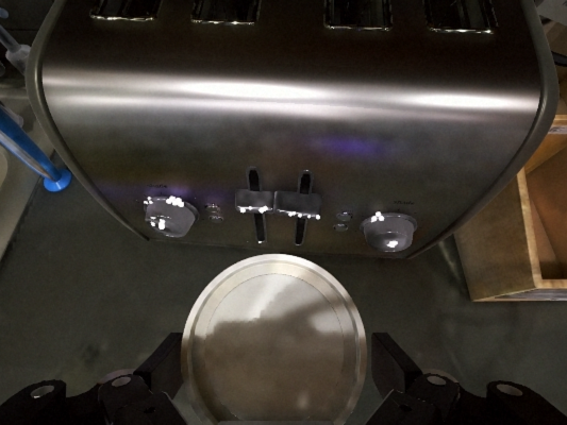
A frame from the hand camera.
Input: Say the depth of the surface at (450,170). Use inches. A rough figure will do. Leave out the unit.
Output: 7
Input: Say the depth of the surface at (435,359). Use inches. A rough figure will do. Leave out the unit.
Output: 11
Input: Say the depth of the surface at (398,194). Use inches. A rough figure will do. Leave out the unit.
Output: 8
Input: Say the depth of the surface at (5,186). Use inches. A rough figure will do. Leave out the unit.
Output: 14
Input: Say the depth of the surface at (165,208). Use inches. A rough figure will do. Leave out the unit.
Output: 8
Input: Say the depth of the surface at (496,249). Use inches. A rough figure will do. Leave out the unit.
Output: 10
